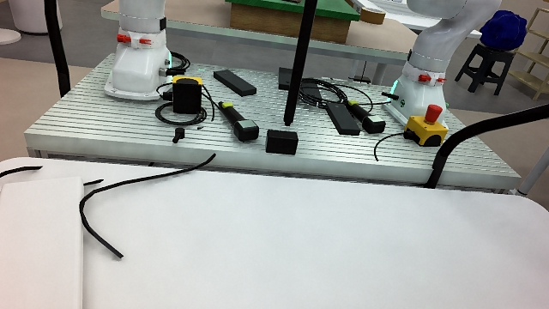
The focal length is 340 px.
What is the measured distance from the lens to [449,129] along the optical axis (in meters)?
1.036

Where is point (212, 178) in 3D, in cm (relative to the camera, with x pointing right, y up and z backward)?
(-13.1, -5.0, -71.9)

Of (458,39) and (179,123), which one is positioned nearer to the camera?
(179,123)

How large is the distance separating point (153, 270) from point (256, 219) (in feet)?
0.657

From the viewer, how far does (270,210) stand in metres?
0.663

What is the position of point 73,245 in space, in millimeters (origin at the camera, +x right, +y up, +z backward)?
(-294, -132, -499)

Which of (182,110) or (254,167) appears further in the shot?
(182,110)

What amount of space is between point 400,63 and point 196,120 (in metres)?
0.828

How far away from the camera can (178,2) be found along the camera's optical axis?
1324mm

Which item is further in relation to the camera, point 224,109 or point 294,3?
point 294,3

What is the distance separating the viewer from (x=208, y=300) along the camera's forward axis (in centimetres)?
49.1

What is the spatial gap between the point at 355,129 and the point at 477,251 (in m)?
0.392

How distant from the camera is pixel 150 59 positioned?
88.8 cm

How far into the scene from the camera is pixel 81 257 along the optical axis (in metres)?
0.490

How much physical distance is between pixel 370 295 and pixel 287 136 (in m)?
0.369

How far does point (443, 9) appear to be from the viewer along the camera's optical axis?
0.888m

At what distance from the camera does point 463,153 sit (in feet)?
3.011

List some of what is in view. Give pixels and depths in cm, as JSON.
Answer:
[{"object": "black handle", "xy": [250, 126], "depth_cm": 77.9}, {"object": "emergency stop button", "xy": [433, 134], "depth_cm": 89.5}]
